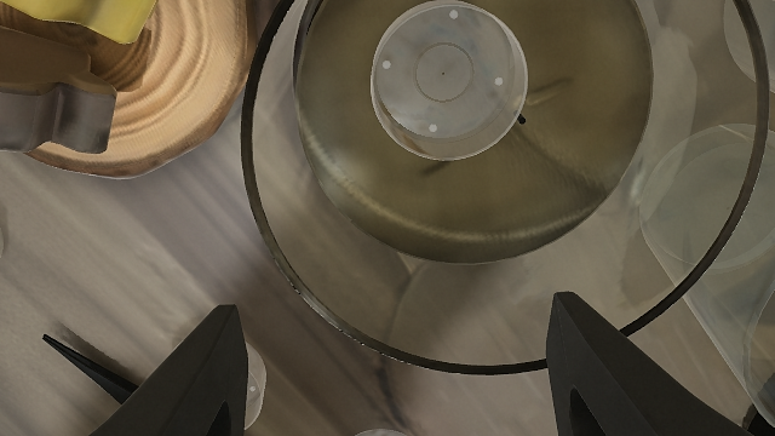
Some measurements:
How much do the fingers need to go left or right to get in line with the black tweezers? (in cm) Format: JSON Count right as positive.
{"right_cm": -9.5}
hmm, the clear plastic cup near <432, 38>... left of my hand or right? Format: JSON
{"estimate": "right"}
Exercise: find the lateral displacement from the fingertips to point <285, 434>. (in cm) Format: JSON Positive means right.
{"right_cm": -3.9}
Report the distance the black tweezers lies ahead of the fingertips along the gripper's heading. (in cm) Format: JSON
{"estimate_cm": 8.4}
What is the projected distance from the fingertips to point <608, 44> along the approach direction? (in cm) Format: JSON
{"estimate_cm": 8.6}
